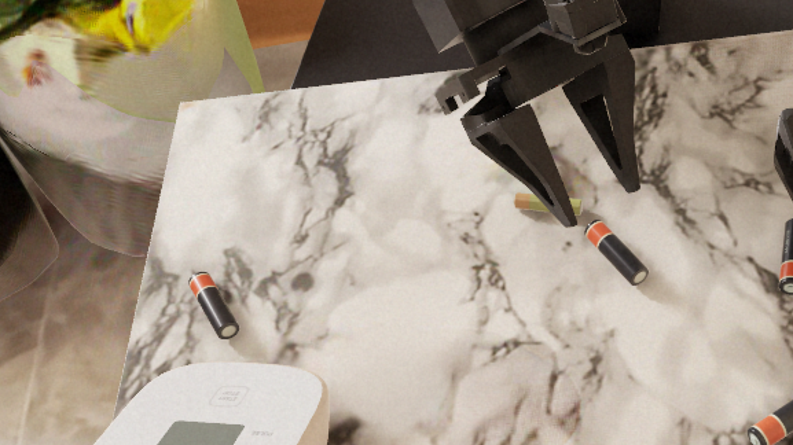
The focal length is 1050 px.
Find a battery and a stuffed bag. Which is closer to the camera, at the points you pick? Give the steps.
Battery: pixel (604, 235), depth ≈ 63.7 cm
Stuffed bag: pixel (96, 153), depth ≈ 115.5 cm
Depths: 63.7 < 115.5
Answer: battery
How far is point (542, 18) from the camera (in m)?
0.565
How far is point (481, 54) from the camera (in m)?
0.573
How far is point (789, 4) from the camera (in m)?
1.097
